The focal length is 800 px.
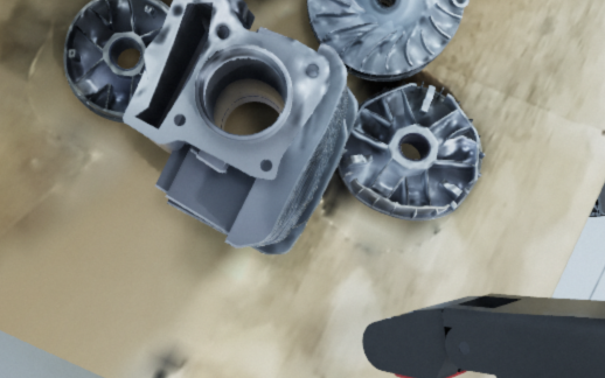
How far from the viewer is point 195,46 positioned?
1.856ft

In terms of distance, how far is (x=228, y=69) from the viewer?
524 millimetres

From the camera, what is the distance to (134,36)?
64.6 centimetres

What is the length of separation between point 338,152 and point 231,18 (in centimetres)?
13.5

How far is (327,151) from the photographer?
555mm

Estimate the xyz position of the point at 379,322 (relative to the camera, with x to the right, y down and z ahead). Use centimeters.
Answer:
(3.8, 6.7, 40.0)

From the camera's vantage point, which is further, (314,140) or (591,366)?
(314,140)

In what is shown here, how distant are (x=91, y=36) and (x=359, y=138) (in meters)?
0.234

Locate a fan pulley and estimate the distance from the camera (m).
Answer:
(442, 1), 0.639 m

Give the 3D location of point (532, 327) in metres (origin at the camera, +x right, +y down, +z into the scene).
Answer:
(0.097, 0.058, 0.334)

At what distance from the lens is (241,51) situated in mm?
487

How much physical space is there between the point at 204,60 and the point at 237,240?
0.114 meters

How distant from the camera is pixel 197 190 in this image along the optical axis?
54.4 cm

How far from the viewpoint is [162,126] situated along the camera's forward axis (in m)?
0.495

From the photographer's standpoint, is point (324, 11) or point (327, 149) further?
point (324, 11)

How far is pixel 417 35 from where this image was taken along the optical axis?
63.9 cm

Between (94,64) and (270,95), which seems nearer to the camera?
(270,95)

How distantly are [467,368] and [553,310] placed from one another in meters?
0.048
